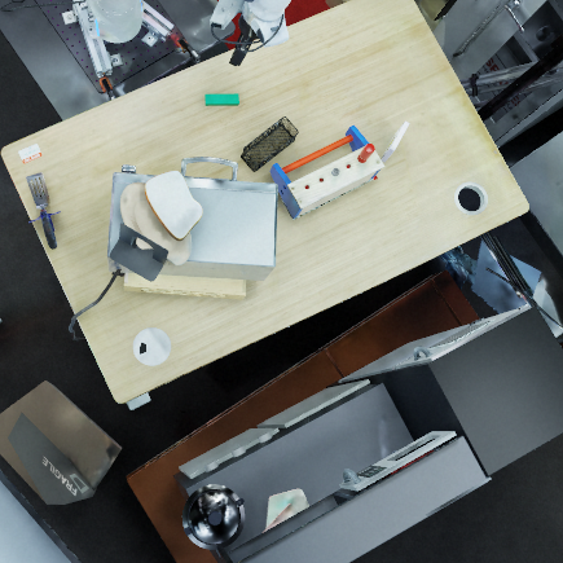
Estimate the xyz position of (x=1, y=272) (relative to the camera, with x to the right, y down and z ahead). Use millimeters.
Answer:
(-998, -32, 3051)

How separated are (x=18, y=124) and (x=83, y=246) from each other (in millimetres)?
1192

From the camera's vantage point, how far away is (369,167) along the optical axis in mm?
2207

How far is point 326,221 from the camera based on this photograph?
7.499 ft

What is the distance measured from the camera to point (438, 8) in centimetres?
333.6

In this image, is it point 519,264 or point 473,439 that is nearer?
point 473,439

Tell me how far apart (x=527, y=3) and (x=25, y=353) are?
80.30 inches

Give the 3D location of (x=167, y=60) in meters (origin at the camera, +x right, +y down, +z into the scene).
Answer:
(-0.334, -0.650, 2.520)

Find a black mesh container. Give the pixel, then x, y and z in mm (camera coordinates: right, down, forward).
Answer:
[245, 159], at (-95, -320, 2271)

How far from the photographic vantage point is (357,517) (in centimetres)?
190.2

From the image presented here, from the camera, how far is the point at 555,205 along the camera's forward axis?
3.172 metres

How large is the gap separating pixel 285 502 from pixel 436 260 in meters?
1.406

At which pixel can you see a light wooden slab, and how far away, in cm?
[189, 290], 212.7 cm

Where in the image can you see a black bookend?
[145, 262]

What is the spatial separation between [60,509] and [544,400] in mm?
1721

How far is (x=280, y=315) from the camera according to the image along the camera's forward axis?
221.9 centimetres

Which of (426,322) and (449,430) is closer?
(449,430)

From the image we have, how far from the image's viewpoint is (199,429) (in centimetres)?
298.1

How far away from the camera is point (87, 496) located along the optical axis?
8.712 feet

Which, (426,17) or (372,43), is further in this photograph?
(426,17)
